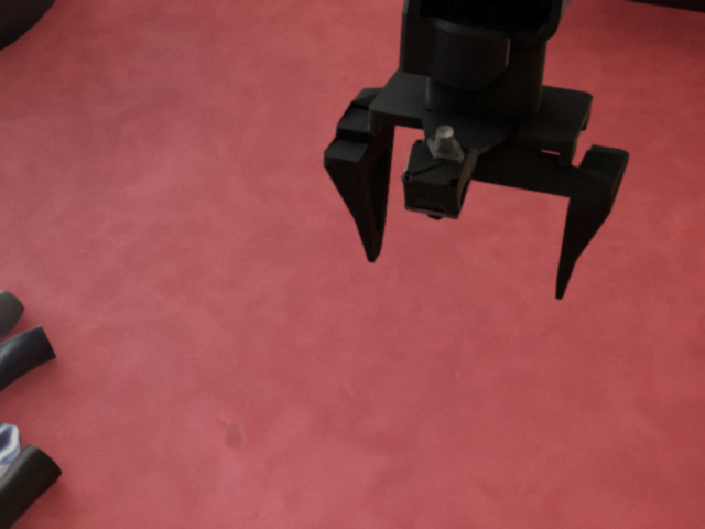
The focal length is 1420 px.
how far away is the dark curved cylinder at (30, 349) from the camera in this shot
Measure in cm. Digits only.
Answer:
83.1
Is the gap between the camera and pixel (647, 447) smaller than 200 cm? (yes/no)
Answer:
yes
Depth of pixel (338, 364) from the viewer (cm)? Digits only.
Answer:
83.2
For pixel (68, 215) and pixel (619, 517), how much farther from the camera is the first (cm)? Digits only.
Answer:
16.3
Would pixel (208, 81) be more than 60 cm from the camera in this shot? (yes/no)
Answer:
yes
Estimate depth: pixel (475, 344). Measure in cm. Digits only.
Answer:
83.3
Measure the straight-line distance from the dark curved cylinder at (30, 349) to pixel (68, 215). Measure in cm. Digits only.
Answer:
12.1
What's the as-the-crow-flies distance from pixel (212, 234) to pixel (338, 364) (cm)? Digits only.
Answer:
13.1
